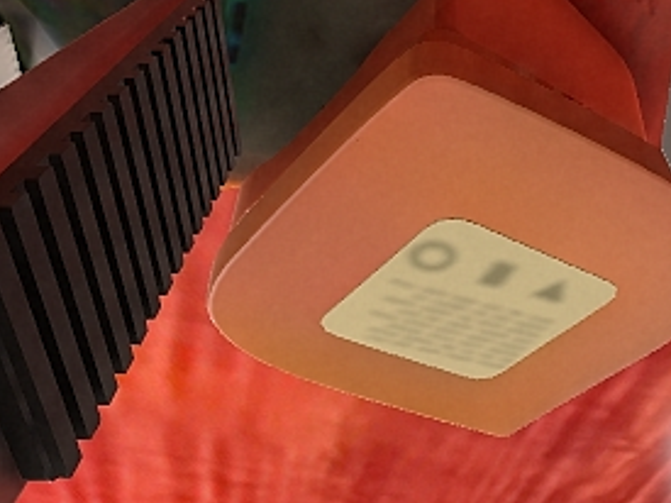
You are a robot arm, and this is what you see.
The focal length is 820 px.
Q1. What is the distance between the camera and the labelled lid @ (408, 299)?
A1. Roughly 177 mm from the viewpoint.

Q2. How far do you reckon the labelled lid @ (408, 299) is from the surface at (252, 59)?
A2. About 58 mm apart.

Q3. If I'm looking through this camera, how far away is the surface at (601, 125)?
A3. Estimated at 145 mm.

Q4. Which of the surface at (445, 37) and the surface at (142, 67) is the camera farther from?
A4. It would be the surface at (445, 37).

